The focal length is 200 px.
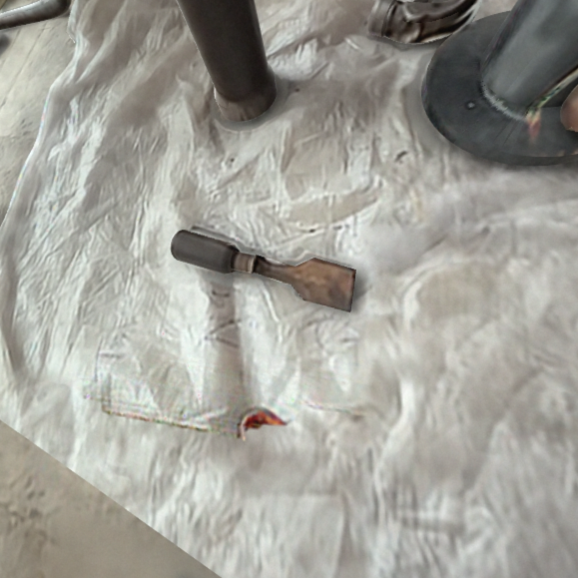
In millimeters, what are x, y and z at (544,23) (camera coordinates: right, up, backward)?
(183, 198, -150)

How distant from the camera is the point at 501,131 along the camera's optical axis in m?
0.19

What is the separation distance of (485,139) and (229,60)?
0.854 feet

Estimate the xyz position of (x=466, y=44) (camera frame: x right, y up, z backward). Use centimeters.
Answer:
(17.8, 25.8, -20.9)

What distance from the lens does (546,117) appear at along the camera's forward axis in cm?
18.2

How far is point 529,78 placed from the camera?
0.17 m

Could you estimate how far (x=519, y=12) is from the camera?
6.33 inches

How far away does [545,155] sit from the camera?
182 mm

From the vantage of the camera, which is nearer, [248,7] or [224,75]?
[248,7]

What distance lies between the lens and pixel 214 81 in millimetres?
224

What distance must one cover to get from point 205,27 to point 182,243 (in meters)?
0.20

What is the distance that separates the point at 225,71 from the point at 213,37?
26mm

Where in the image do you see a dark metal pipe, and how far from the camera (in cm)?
[245,91], 22.6 cm

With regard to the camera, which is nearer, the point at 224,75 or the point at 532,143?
the point at 532,143

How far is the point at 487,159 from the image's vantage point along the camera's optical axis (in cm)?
19.7

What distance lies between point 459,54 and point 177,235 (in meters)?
0.34

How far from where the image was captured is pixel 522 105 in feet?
0.61

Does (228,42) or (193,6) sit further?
(228,42)
